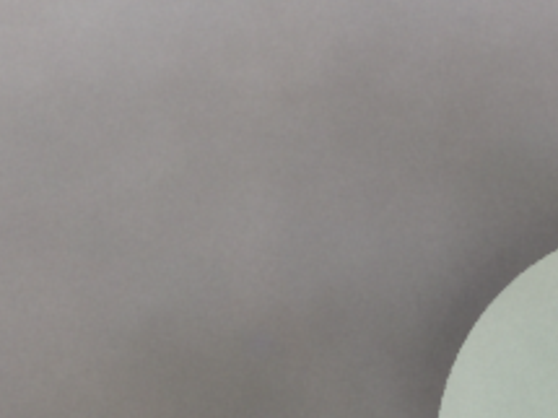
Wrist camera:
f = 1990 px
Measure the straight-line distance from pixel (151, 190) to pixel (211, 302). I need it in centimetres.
2.0 centimeters

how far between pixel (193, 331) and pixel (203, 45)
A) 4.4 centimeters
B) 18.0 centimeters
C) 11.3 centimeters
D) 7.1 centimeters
A

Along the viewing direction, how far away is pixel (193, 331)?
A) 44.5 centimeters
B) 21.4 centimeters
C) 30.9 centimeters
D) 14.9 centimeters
C

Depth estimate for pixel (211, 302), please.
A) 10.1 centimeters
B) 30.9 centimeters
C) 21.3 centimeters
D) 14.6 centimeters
B

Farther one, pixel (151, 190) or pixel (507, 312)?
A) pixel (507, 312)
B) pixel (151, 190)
B

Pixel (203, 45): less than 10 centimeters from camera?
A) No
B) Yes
A

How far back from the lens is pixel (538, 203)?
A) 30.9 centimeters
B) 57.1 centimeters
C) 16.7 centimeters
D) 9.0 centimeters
A

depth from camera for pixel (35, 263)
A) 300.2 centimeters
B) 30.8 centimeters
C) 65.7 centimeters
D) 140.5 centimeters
B

